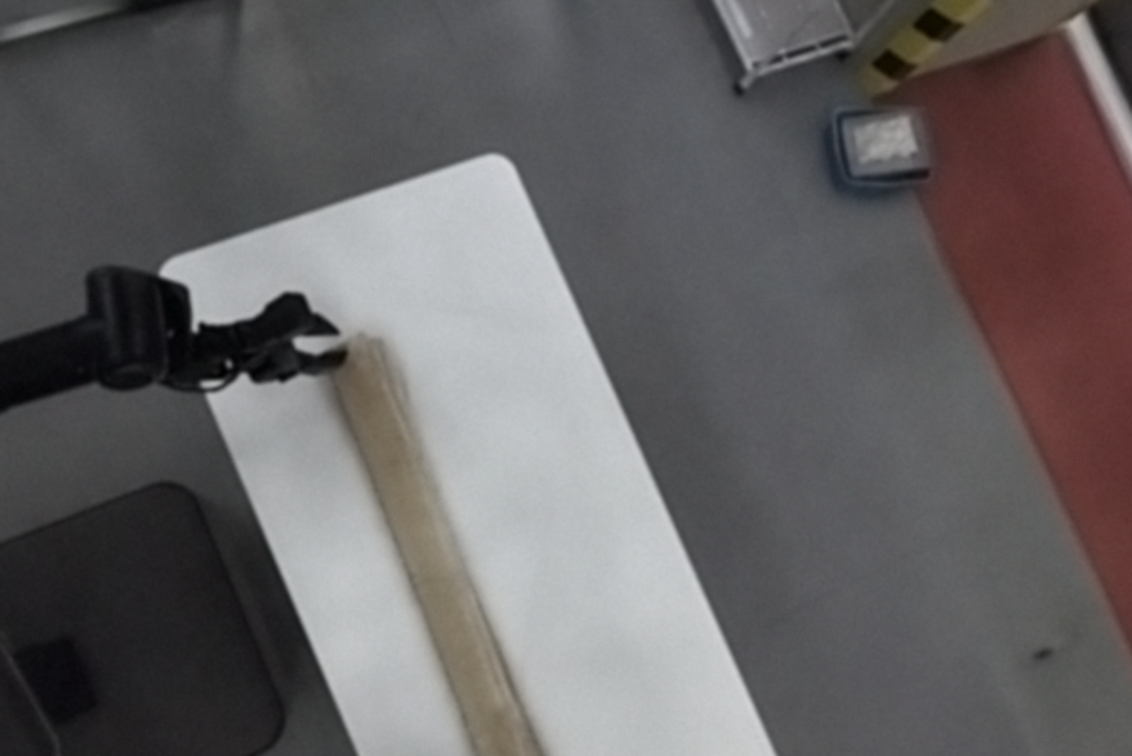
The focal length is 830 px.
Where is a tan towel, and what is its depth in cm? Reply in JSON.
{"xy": [409, 515], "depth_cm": 126.2}
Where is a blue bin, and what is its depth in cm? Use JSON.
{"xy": [874, 143], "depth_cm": 241.1}
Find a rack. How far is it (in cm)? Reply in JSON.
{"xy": [777, 14], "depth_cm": 241.4}
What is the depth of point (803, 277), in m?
2.40
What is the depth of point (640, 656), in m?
1.32
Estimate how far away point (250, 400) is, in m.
1.25
